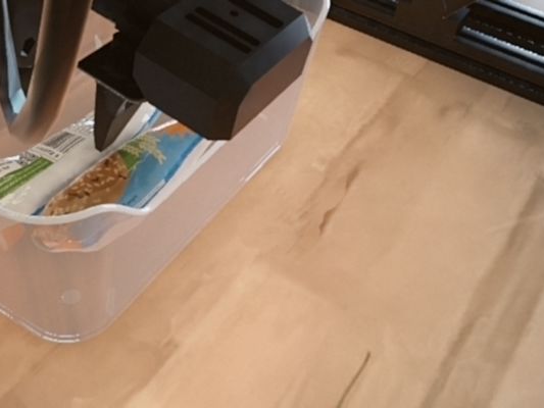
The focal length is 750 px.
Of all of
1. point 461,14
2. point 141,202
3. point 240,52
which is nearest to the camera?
point 240,52

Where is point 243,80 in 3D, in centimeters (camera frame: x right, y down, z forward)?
(-0.9, -4.0, 24.2)

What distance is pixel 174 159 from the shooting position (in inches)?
13.49

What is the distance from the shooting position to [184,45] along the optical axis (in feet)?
0.80

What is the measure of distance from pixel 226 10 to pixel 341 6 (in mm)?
250

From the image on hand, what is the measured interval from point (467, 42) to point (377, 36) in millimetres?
59

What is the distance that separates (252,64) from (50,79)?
6.13 inches

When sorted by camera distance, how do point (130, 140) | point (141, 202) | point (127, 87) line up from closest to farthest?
1. point (127, 87)
2. point (141, 202)
3. point (130, 140)

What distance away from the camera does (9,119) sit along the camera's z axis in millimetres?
138

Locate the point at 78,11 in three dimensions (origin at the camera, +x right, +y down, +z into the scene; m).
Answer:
(-0.022, -0.021, 0.083)

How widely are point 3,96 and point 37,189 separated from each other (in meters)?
0.18

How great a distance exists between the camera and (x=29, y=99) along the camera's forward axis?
0.10 metres

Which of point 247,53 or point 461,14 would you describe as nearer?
point 247,53

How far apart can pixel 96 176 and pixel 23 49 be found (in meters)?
0.12

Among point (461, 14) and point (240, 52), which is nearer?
point (240, 52)

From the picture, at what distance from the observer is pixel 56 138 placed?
354mm

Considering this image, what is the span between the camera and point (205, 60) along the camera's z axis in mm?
242

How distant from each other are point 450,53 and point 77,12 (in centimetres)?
41.5

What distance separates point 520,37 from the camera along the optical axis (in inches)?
19.55

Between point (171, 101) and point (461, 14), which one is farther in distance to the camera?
point (461, 14)

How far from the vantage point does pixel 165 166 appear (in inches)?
13.36

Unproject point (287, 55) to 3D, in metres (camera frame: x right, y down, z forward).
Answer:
(0.005, -0.051, 0.259)

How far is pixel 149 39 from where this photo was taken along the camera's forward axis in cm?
24.6
